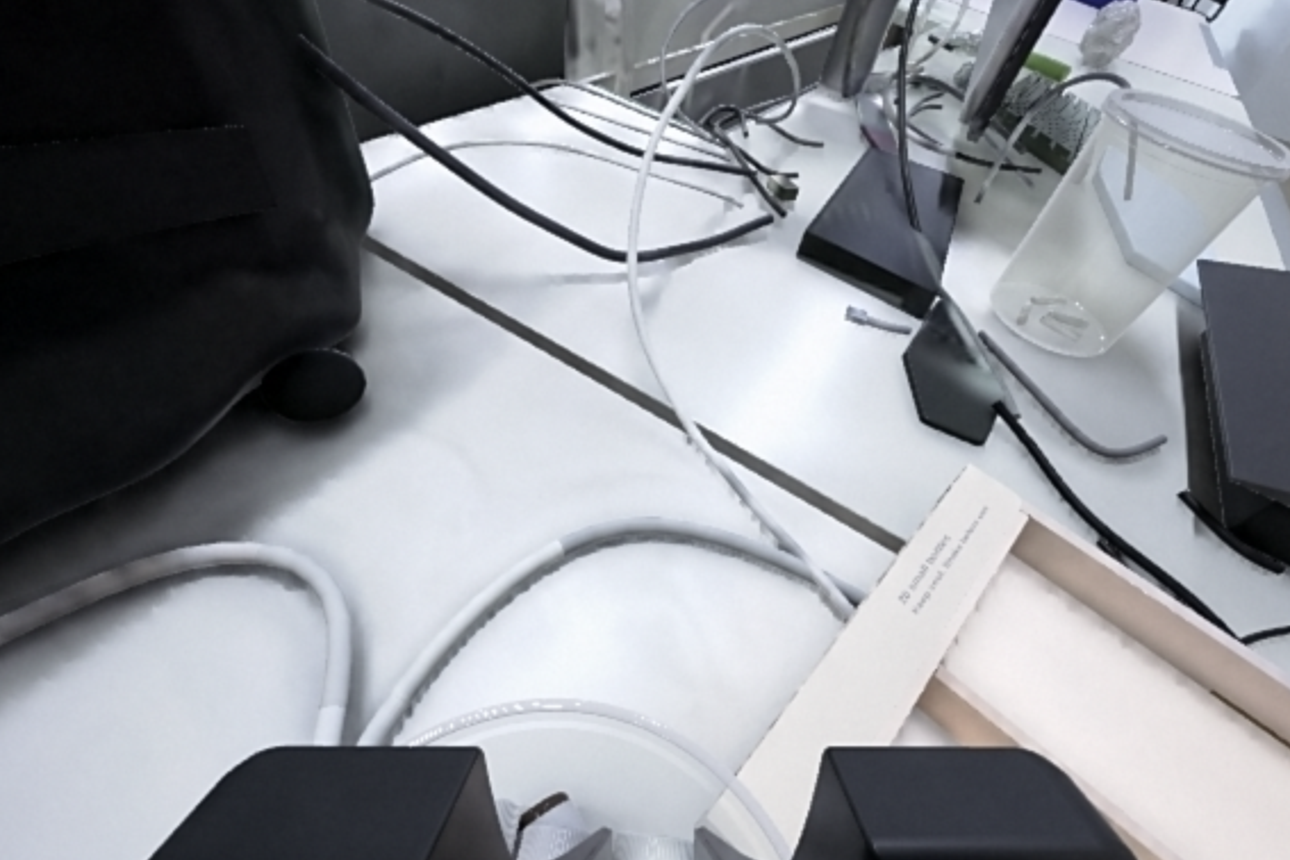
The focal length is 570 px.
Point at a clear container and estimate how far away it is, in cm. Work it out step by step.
Position in the image: (1077, 242)
Opposite edges: (1050, 198), (1175, 277)
Size in pixels = sqrt((1175 - 1050)^2 + (277 - 198)^2) = 148 px
Real size ≈ 9.2 cm
Depth = focal length * real size / size in pixels = 570 * 9.2 / 148 = 35.4 cm
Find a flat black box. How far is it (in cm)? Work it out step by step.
Position in the image: (904, 262)
Opposite edges: (832, 194), (948, 253)
Size in pixels = sqrt((948 - 832)^2 + (253 - 194)^2) = 130 px
Real size ≈ 10.4 cm
Depth = focal length * real size / size in pixels = 570 * 10.4 / 130 = 45.6 cm
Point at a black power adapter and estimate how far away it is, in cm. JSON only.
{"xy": [963, 374], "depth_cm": 37.1}
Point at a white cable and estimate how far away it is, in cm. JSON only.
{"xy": [340, 615], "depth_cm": 19.3}
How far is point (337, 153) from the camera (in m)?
0.302
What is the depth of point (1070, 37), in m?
1.316
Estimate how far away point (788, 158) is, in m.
0.567
